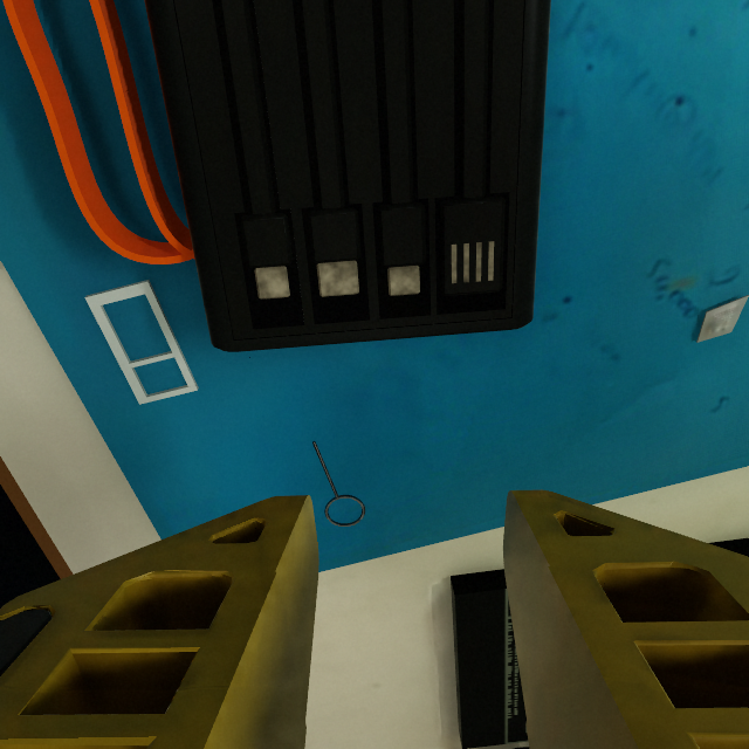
gripper pushed 2 inches where it points... still short of the spot at pixel (309, 445)?
Answer: Yep
Along the approach axis only, how far from the fingertips to the spot at pixel (574, 81)? In inches, please.
Answer: Roughly 3.5 inches ahead of the tips.
How far ahead of your fingertips is the spot at pixel (153, 247), counting only the way the gripper faces? In inches, please.
Answer: 2.7 inches in the pointing direction.
Is the spot at pixel (574, 81) leftward or rightward of the gripper?
Answer: The spot at pixel (574, 81)? right.
